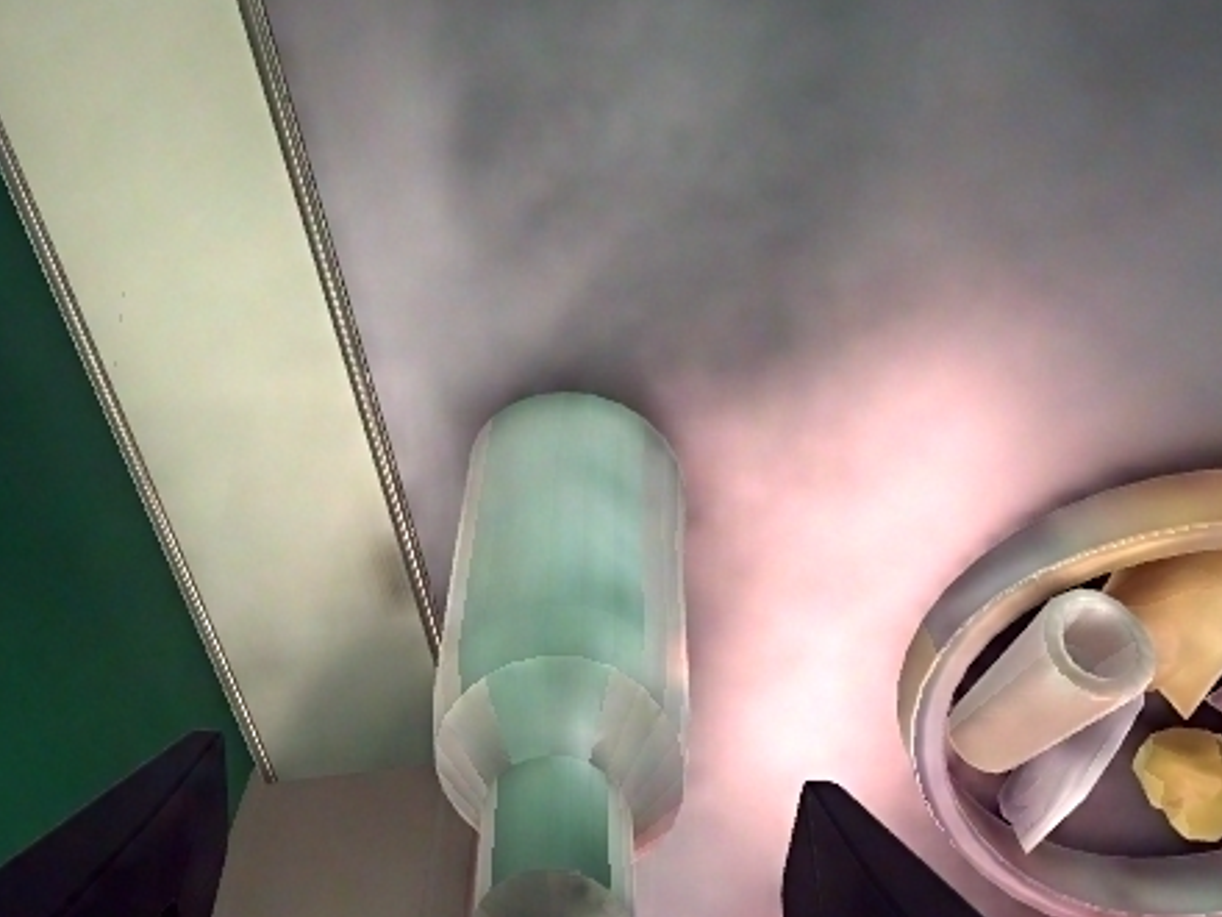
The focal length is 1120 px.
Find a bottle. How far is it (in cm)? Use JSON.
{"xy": [562, 568], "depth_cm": 11.8}
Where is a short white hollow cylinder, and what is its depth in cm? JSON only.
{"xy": [1073, 637], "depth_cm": 16.0}
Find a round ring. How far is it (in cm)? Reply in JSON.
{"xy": [1173, 507], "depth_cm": 15.5}
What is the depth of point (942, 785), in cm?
17.8
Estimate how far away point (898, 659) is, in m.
0.180
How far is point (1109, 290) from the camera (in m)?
0.150
